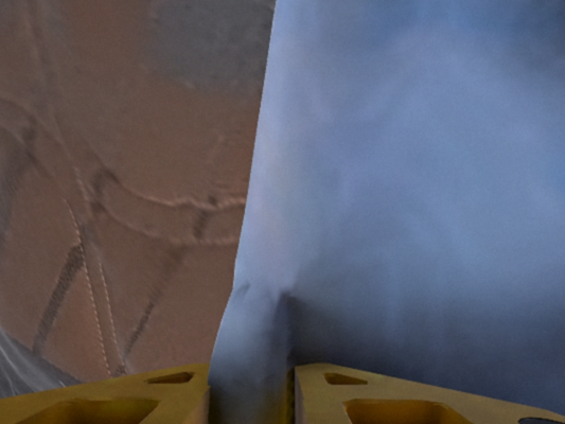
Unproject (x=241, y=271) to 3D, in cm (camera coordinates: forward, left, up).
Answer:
(6.4, 0.6, -0.8)

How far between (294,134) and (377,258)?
0.02m

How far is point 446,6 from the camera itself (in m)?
0.06

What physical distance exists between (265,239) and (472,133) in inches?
1.36

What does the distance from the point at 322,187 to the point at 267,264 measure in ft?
0.04

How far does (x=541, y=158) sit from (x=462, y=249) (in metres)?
0.02

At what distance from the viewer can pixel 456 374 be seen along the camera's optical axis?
75mm

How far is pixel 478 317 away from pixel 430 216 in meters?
0.02

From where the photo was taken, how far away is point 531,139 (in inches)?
2.57

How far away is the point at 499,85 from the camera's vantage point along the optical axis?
0.211 ft

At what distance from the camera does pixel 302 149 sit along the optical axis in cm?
6.6

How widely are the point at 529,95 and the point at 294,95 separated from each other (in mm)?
33

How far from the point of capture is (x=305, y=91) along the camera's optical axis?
0.07 metres

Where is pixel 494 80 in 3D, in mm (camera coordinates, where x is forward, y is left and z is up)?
(64, -30, 19)

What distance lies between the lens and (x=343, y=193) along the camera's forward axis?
6.6 cm

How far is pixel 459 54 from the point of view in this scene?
0.06m

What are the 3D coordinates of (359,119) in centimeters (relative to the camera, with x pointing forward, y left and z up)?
(6.7, -1.2, 1.4)

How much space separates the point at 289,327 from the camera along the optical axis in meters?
0.06
